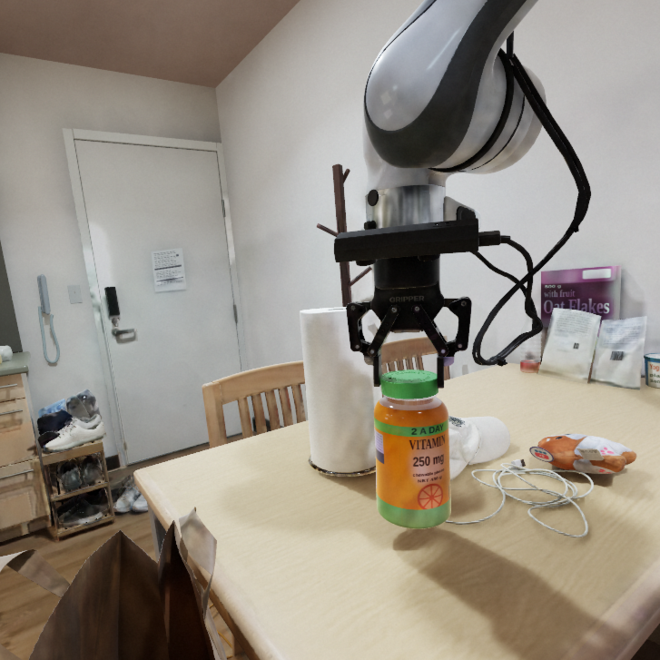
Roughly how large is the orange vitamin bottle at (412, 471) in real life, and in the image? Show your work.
True size ≈ 15.8 cm
Opposite edges: (410, 399), (414, 529)
Size in pixels = √((414 - 410)² + (529 - 399)²) = 130 px
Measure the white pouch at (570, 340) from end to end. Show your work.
True size ≈ 20.3 cm
Opposite edges: (562, 379), (577, 310)
Size in pixels = √((577 - 562)² + (379 - 310)²) = 71 px
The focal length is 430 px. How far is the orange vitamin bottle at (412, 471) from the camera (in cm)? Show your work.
Depth = focal length · true size / size in pixels = 430 · 15.8 / 130 = 52.3 cm
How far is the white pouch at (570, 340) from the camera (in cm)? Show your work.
Depth = focal length · true size / size in pixels = 430 · 20.3 / 71 = 122.9 cm
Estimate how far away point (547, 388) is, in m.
1.196
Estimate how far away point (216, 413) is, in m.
1.140
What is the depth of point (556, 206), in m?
1.342
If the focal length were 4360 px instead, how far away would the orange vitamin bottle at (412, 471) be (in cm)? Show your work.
Depth = focal length · true size / size in pixels = 4360 · 15.8 / 130 = 529.9 cm
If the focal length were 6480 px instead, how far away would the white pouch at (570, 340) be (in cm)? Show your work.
Depth = focal length · true size / size in pixels = 6480 · 20.3 / 71 = 1852.7 cm
